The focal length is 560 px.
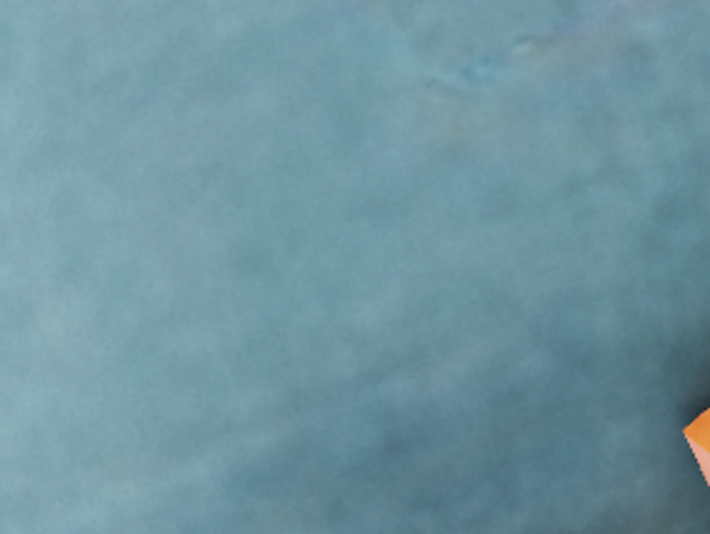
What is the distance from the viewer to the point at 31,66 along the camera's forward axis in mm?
119

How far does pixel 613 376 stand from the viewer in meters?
0.125

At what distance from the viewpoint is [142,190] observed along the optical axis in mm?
122

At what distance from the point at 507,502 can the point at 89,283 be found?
11.8cm

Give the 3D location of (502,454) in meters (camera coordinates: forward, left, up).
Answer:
(0.128, -0.036, -0.045)

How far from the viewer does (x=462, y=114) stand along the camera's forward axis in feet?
0.392

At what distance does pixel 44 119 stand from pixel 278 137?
0.196 ft

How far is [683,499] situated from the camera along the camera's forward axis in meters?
0.129

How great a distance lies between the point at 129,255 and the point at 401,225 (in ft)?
0.207

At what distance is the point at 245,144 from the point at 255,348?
4.6cm

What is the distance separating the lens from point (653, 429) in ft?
0.416

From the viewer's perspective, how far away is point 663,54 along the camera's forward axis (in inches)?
4.59

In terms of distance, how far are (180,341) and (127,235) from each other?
2.8cm

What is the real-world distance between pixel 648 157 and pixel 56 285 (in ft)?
0.481

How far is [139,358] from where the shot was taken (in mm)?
126

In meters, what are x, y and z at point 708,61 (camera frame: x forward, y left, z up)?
(0.116, -0.089, 0.055)

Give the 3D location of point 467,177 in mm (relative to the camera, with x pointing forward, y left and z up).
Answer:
(121, -25, 20)

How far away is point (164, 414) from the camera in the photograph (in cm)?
12.8
